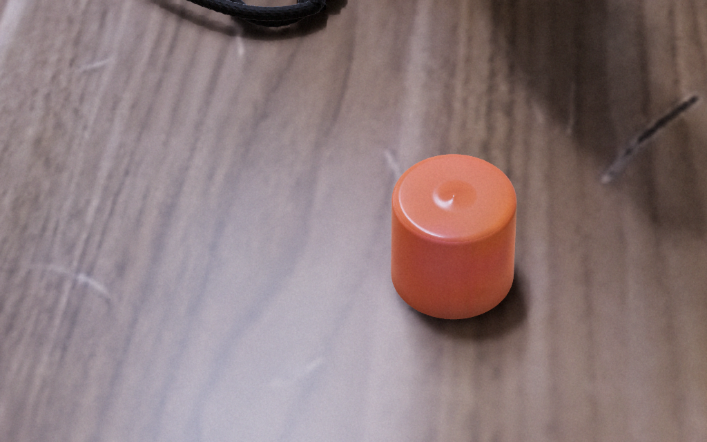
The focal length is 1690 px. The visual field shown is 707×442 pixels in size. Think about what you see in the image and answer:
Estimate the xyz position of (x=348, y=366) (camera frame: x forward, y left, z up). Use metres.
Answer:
(0.357, 0.001, -0.031)

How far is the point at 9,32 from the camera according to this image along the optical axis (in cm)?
43.3

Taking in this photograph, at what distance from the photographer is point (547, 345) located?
360 mm

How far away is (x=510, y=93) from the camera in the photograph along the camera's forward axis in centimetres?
41.3

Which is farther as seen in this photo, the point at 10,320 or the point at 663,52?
the point at 663,52

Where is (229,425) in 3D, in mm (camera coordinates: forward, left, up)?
(348, 26, -42)

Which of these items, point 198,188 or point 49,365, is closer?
point 49,365

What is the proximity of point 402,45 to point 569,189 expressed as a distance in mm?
64

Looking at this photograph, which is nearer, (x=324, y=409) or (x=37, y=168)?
(x=324, y=409)

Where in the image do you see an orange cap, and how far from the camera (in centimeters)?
(453, 243), 34.8 centimeters

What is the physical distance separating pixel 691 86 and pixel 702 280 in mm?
63

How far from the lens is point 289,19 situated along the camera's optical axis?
0.43 meters

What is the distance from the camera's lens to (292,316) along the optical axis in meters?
0.37

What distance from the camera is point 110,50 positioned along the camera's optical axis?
428mm

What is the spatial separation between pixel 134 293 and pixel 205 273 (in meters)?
0.02

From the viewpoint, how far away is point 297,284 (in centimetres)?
37.3

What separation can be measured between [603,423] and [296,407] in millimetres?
63

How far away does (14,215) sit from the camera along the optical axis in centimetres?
39.0
